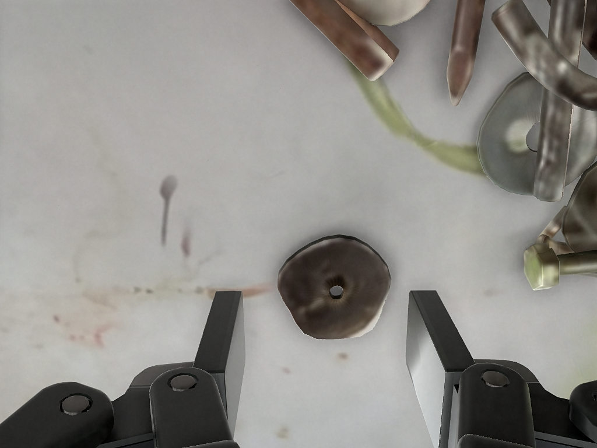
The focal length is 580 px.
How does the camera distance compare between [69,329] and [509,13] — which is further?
[69,329]

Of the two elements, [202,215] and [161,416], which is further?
[202,215]

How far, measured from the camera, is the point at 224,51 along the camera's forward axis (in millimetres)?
150

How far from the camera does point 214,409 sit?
9.7 cm

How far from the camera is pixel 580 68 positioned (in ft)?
0.497

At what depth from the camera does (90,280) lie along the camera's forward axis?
0.564 feet

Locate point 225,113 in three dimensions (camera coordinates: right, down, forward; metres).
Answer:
(-0.020, -0.030, 0.156)

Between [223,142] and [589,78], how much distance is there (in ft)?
0.304

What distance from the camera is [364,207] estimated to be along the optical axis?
164mm

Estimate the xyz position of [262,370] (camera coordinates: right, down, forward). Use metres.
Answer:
(-0.011, 0.046, 0.182)

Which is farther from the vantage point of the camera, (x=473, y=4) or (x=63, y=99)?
(x=63, y=99)

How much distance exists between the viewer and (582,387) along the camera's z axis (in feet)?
0.335

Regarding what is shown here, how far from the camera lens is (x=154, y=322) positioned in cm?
17.7

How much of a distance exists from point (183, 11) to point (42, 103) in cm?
4.6

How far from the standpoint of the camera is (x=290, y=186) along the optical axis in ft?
0.533

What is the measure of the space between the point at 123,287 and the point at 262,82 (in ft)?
0.241

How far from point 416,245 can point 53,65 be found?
0.111 metres

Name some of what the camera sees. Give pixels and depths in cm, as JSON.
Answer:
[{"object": "hex bolt", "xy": [544, 266], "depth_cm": 15.7}, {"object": "long rusty nail", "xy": [464, 21], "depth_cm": 13.6}, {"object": "dark brown washer", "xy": [361, 269], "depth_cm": 16.7}, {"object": "rusty rod", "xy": [336, 16], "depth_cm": 13.8}]
